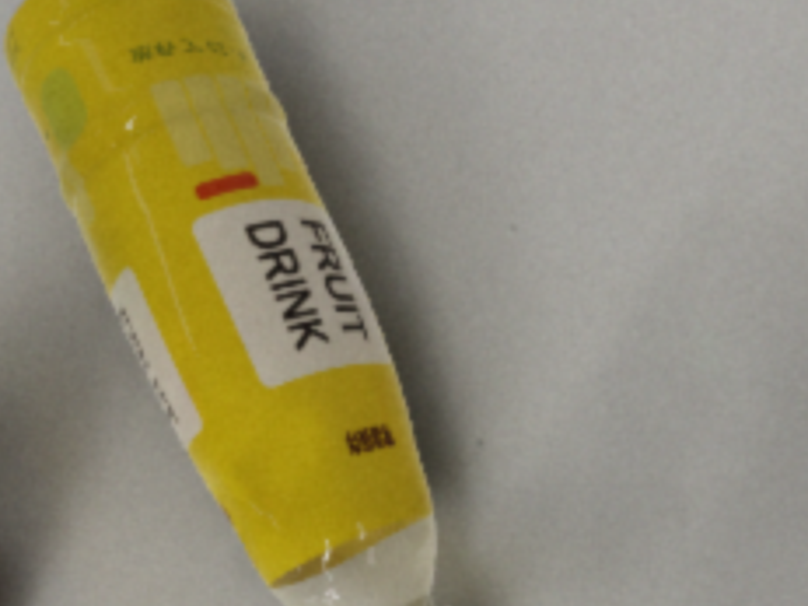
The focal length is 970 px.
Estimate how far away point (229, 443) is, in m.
0.237
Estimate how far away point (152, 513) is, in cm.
29.2
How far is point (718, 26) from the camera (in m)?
0.312
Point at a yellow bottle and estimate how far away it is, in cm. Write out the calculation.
Position in the image: (264, 320)
Endpoints: (140, 359), (350, 262)
Size in the image = √((350 - 140)² + (359 - 262)²) = 231 px
Actual size ≈ 6.0 cm
Depth = focal length · actual size / size in the image = 970 · 6.0 / 231 = 25.2 cm
